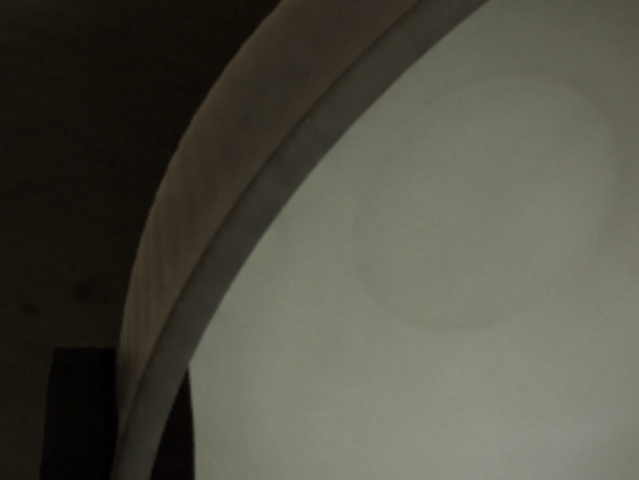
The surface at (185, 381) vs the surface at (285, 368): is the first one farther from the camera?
nope
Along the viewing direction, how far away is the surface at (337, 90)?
10.5 cm
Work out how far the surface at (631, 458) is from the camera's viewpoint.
22.1 cm
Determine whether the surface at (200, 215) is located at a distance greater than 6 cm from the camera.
yep
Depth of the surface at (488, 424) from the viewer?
21.7 cm
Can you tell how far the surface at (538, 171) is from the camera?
20.2 cm
